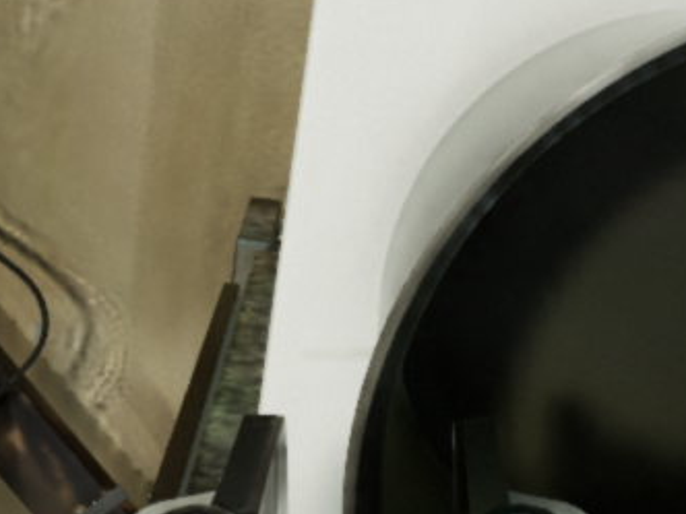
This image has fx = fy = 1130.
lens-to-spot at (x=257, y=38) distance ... 116.8 cm
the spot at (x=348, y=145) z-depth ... 27.6 cm
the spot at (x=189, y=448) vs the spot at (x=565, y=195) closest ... the spot at (x=565, y=195)
